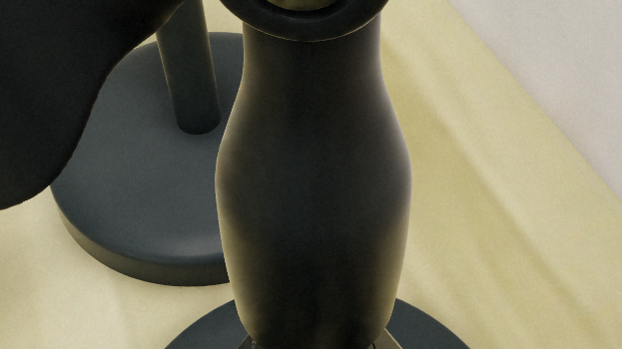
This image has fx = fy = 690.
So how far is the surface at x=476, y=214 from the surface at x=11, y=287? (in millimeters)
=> 162 mm
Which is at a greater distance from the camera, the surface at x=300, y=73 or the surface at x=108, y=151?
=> the surface at x=108, y=151
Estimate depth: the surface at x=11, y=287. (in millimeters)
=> 232 mm
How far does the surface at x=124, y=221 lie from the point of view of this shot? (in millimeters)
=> 227 mm
